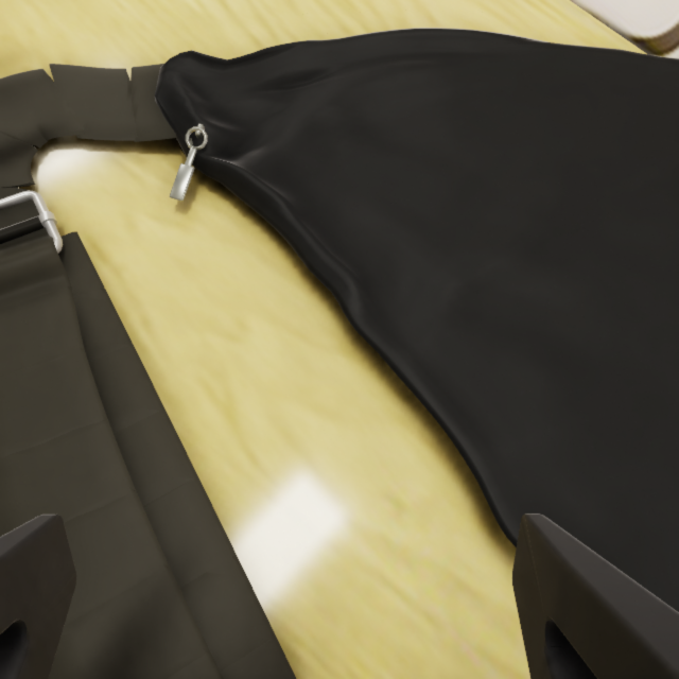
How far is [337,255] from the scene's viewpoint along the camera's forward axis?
0.668ft

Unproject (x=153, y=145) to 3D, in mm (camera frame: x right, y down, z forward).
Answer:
(-71, -74, 231)

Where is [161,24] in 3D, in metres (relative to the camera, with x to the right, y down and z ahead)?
(-0.075, -0.133, 0.257)

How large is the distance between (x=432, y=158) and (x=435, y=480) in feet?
0.39

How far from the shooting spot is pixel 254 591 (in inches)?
6.58

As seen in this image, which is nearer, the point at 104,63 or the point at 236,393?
the point at 236,393

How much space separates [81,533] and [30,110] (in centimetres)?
15.7

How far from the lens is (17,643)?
8.1 cm

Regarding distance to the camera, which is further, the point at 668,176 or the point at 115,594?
the point at 668,176

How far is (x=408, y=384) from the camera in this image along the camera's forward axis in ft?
0.60

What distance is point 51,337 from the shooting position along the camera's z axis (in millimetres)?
188

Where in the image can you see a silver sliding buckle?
(21, 227)

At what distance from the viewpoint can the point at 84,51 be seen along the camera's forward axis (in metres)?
0.25

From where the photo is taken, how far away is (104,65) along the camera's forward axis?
245 mm

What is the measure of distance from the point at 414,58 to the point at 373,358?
0.418 feet

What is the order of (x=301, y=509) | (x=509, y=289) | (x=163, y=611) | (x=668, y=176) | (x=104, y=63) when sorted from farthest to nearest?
(x=104, y=63), (x=668, y=176), (x=509, y=289), (x=301, y=509), (x=163, y=611)

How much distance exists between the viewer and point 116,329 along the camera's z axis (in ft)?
0.64

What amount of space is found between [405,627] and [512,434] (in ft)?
0.21
